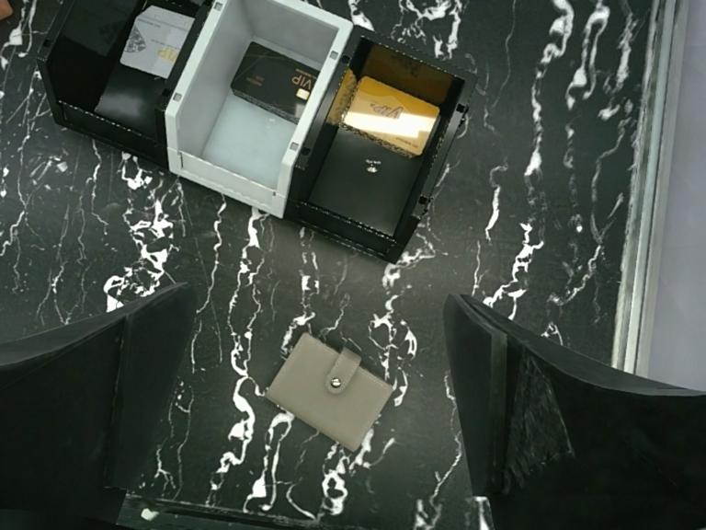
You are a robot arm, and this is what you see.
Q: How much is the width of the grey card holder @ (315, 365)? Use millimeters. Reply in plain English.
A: Close to 105 mm.
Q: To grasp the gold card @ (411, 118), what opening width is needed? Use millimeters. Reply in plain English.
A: Maybe 53 mm.
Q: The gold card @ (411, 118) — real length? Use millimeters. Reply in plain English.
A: Roughly 85 mm at its longest.
